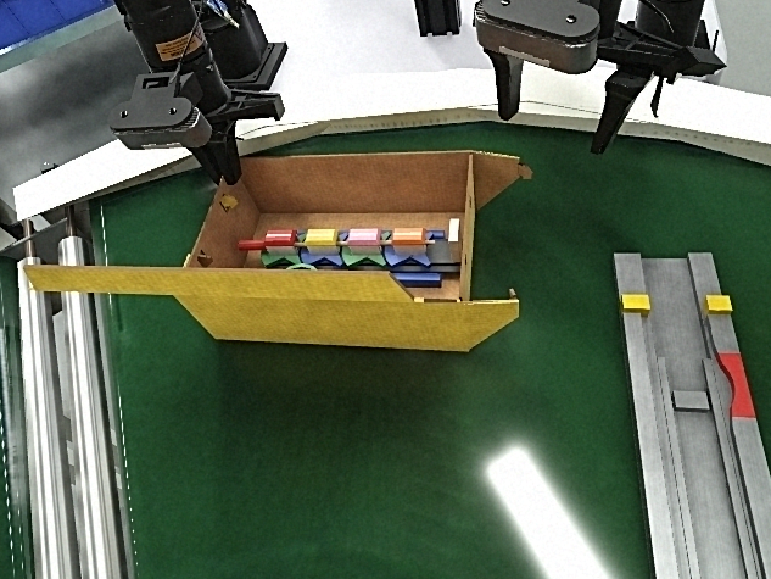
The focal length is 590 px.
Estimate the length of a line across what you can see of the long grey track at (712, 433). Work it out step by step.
True size ~ 8.9 cm
Endpoints: (634, 443), (758, 428)
Size in pixels = sqrt((758 - 634)**2 + (443 - 428)**2) = 125 px
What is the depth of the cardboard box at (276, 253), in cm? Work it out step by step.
True size ~ 19.1 cm
Endpoints: (272, 341), (281, 156)
Size in pixels = sqrt((281 - 272)**2 + (341 - 156)**2) = 185 px
Depth = focal length * true size / size in pixels = 590 * 19.1 / 185 = 60.9 cm
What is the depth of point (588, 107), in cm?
65.0
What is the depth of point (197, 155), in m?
0.591
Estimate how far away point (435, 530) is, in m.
0.456
